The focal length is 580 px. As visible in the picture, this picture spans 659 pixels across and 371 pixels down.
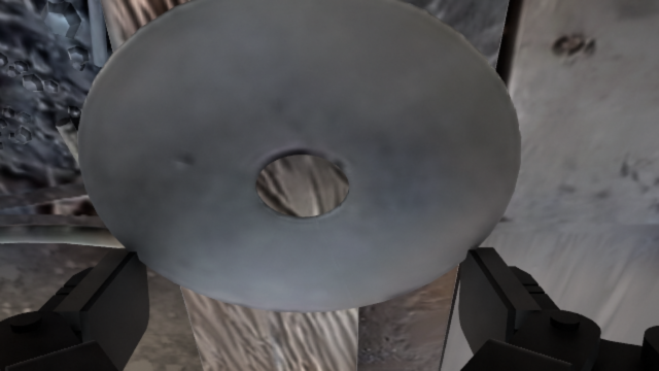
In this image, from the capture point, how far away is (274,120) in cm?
11.3

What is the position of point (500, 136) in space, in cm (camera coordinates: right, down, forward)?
(3.5, -1.0, 11.7)

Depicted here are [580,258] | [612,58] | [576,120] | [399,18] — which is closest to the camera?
[399,18]

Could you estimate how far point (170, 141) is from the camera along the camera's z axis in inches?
4.58

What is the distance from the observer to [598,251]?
36.4 centimetres

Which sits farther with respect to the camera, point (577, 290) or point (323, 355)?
point (577, 290)

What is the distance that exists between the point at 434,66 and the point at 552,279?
31.0 centimetres

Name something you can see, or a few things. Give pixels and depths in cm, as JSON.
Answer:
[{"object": "grey disc", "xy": [242, 95], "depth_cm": 10.9}]

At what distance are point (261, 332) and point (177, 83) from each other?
15.6 cm

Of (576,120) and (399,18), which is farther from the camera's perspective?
(576,120)

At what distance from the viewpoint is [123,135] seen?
0.377 feet

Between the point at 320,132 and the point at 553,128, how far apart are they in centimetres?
21.6

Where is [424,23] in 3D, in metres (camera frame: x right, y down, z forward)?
(0.016, -0.028, 0.099)

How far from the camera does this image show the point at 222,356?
0.829 feet

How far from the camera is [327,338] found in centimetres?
24.1

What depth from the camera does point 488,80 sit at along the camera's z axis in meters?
0.108

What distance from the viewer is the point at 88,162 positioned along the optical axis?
120 mm

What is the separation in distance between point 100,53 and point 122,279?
154mm
